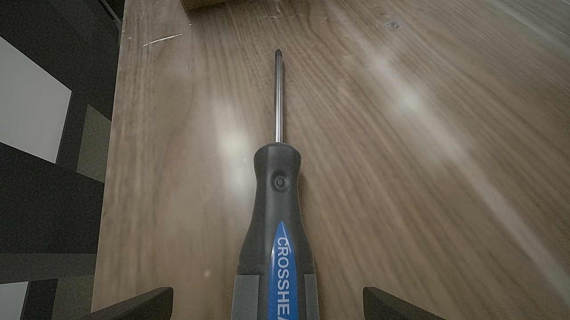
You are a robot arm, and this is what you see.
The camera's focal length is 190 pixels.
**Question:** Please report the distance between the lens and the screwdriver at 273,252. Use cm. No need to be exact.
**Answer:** 7 cm

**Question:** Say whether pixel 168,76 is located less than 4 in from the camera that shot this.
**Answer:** No

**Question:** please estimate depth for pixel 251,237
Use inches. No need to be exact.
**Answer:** 3 in

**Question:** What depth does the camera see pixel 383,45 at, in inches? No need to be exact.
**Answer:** 7 in

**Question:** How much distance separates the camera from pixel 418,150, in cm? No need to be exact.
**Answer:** 13 cm

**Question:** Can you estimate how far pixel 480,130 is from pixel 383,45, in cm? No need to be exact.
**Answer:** 11 cm

